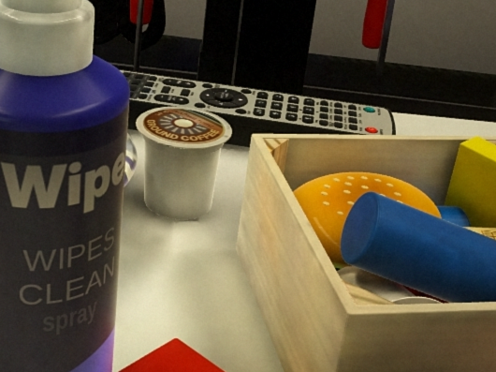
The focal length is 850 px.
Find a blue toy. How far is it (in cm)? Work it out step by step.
Position in the image: (373, 247)
Edges: (417, 290), (444, 219)
Span in the image = √((444 - 417)² + (290 - 219)²) = 76 px
Real span ≈ 2.8 cm
Distance = focal length × real span / span in the image = 850 × 2.8 / 76 = 31.3 cm
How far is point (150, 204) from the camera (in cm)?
43.7
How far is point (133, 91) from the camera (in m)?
0.526
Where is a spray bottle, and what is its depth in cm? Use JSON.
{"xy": [65, 167], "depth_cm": 22.0}
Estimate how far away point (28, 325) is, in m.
0.237
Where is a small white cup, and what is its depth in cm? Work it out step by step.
Position in the image: (182, 182)
Edges: (183, 107), (183, 219)
Span in the image = 219 - 107 = 112 px
Real span ≈ 5.9 cm
Distance = focal length × real span / span in the image = 850 × 5.9 / 112 = 44.8 cm
